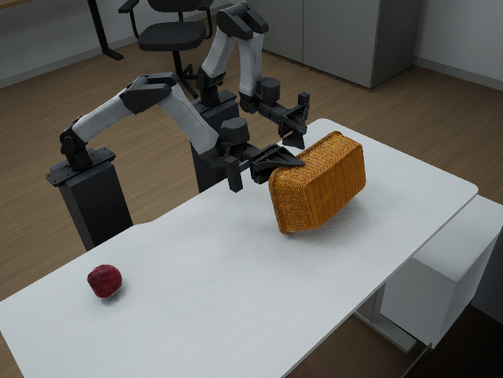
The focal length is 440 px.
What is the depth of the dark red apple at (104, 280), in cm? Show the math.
Real size ≈ 7.2 cm
Edge pixels: (92, 289), (119, 271)
Size in pixels = √((119 − 92)² + (289 − 271)²) = 32 px
Distance = focal length × real size ÷ size in pixels = 440 × 7.2 ÷ 32 = 99.0 cm
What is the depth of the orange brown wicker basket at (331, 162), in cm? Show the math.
Real size ≈ 27.9 cm
Edge pixels: (275, 213), (362, 154)
Size in pixels = √((362 − 275)² + (213 − 154)²) = 105 px
Distance = focal length × real size ÷ size in pixels = 440 × 27.9 ÷ 105 = 116.9 cm
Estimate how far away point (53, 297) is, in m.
1.069
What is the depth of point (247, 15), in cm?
125.0
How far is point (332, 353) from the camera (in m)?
1.747
